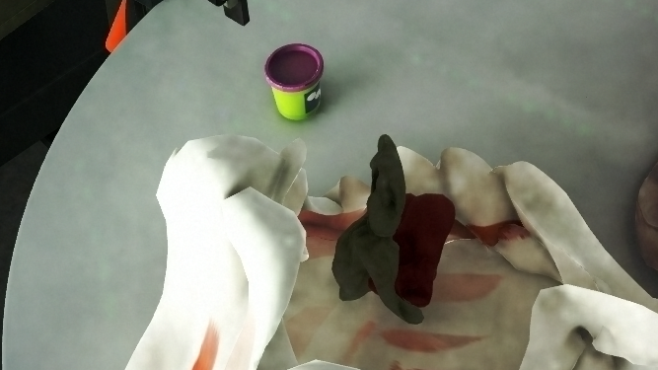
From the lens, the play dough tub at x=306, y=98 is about 4.6 feet away.
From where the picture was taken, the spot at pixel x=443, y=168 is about 4.3 feet away.
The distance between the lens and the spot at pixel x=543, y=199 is 4.1 feet.
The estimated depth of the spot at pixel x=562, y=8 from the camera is 4.9 feet.
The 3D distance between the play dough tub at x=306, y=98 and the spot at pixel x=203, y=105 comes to 0.3 feet.
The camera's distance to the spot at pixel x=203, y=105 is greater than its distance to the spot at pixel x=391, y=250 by 0.8 feet.
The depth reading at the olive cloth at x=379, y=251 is 4.0 feet.
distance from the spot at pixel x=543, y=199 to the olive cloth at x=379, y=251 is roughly 0.4 feet
